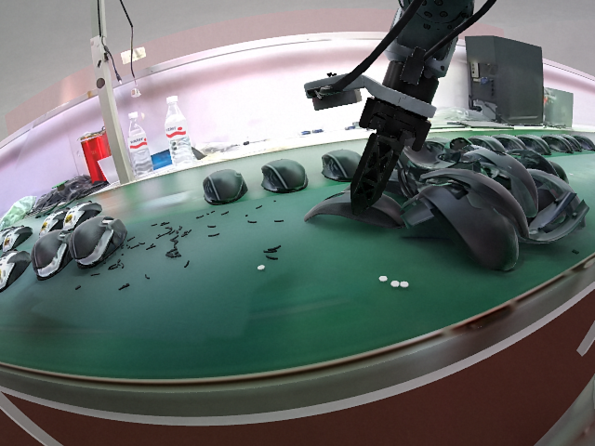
The camera is separated from the dark computer mouse at pixel [221, 187] by 40.6 cm.
The camera is separated from the clear water bottle at pixel [183, 150] by 74.2 cm.
The actual distance between the dark computer mouse at pixel [221, 187] and the dark grey computer case at pixel [522, 74] is close to 137.0 cm.
The dark grey computer case at pixel [522, 74] appears at a camera distance of 83.9 cm.
From the spot at pixel [577, 143] to the clear water bottle at pixel [183, 150] it is 115.7 cm.
The distance between the lens and the spot at pixel [577, 143] is 47.0 cm.
Between the spot at pixel [442, 13] and the spot at pixel [402, 145], the one that lies farther from the camera is the spot at pixel [402, 145].
The estimated depth of the spot at pixel [475, 256] from the camera is 18.1 cm.
